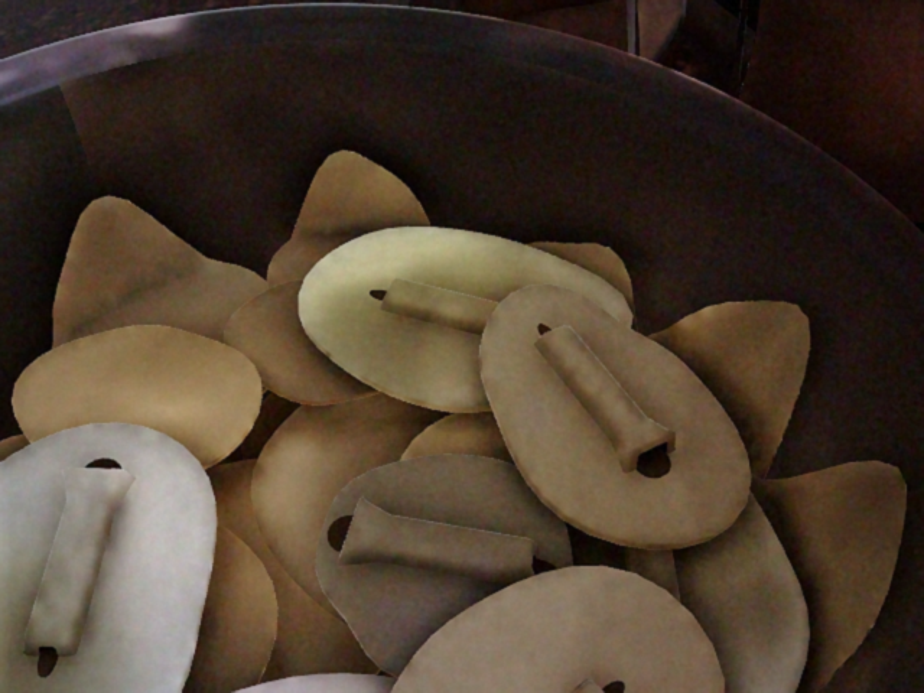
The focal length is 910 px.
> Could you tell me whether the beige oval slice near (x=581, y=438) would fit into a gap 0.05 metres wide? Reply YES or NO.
NO.
